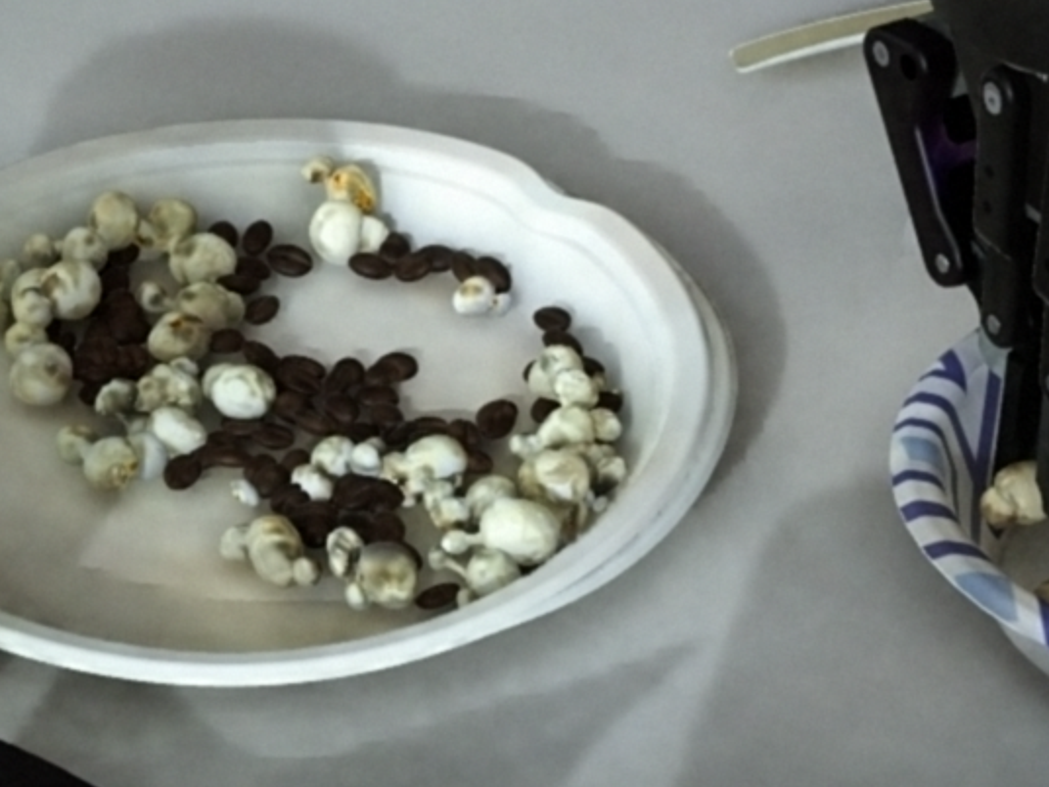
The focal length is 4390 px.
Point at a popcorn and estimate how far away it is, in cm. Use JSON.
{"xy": [1020, 506], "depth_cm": 95.7}
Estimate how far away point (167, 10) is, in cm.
119.2
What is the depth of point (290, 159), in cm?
109.7
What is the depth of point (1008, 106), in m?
0.91
